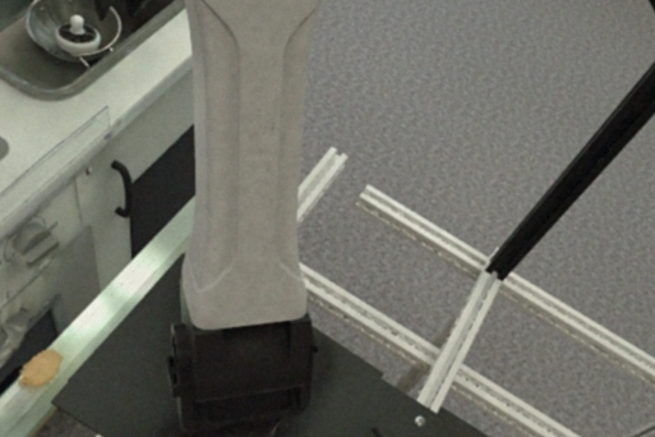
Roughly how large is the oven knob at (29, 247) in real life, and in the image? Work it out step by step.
Real size ≈ 4.1 cm
Edges: (16, 261), (48, 229)
Size in pixels = √((48 - 16)² + (261 - 229)²) = 45 px
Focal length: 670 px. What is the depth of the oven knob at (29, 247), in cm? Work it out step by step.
Depth = focal length × real size / size in pixels = 670 × 4.1 / 45 = 61.0 cm
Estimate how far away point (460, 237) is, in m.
1.498
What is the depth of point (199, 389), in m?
0.382
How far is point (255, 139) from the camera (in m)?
0.313
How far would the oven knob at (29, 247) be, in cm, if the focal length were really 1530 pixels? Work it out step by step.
Depth = focal length × real size / size in pixels = 1530 × 4.1 / 45 = 139.4 cm
